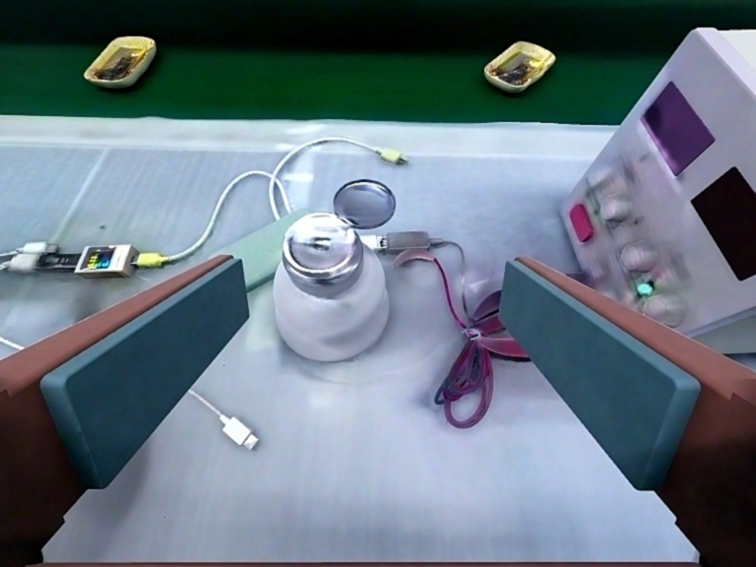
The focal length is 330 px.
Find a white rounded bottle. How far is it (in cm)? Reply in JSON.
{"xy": [327, 319], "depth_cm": 19.9}
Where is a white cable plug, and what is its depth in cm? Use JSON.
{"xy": [235, 426], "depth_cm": 21.9}
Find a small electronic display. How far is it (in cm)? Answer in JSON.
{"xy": [108, 267], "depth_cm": 26.8}
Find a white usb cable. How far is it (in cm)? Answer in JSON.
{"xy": [157, 259], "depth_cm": 27.5}
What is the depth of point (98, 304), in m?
0.27
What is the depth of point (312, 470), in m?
0.21
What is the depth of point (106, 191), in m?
0.32
